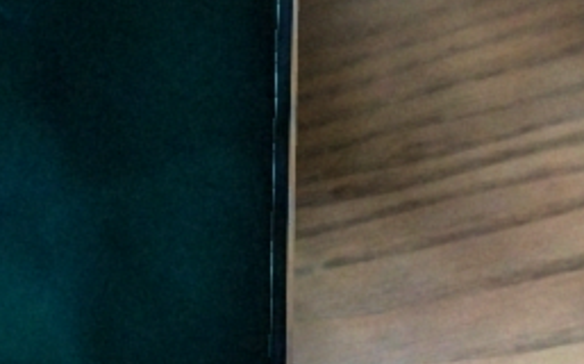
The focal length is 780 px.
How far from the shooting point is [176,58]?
127 mm

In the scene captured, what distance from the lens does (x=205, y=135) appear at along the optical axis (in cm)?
12.5

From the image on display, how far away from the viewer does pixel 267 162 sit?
12.2 centimetres

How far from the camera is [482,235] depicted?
0.173 metres

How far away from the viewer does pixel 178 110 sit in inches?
4.95

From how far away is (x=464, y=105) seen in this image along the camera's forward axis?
0.176 meters

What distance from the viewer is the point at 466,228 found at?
0.173 meters

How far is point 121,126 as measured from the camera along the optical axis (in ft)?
0.417
